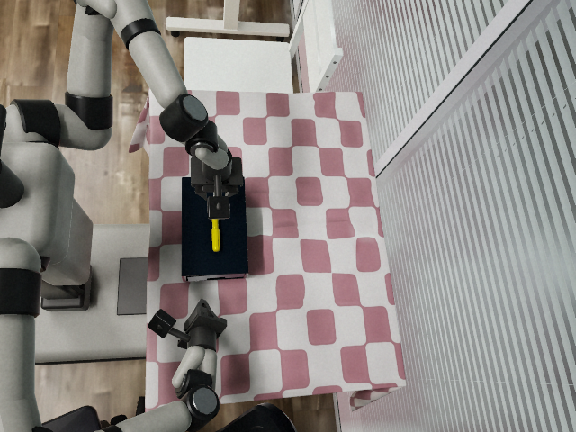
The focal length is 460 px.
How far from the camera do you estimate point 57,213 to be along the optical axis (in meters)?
0.775

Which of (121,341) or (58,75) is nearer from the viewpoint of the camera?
(121,341)

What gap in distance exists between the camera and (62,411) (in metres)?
1.622

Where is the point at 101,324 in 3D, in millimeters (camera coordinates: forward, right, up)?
(1542, -629, -366)

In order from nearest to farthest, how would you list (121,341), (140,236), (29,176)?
(29,176)
(121,341)
(140,236)

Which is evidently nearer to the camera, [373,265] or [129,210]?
[373,265]

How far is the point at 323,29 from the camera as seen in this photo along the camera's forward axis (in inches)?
53.36

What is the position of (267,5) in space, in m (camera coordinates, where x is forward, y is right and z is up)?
(2.342, -0.104, 1.075)

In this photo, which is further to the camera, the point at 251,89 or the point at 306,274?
the point at 251,89

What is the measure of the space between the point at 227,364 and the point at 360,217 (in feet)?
1.645

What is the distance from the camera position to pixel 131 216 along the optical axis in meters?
1.883

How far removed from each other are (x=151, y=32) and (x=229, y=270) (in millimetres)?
522

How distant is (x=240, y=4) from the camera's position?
2316 mm

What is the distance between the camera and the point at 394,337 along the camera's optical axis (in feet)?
3.701

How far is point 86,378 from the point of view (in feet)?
5.472

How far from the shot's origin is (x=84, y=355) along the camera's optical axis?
4.965 feet

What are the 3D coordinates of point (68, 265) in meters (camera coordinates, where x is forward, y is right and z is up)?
(0.947, -0.454, -0.102)

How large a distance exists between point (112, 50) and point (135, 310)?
1.250 metres

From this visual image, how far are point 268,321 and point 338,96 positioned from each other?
2.200ft

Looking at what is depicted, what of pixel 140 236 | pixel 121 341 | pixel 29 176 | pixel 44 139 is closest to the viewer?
pixel 29 176

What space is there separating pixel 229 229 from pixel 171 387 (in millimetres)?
374

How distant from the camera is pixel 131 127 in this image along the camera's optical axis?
6.588 feet

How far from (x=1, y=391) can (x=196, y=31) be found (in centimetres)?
191.4
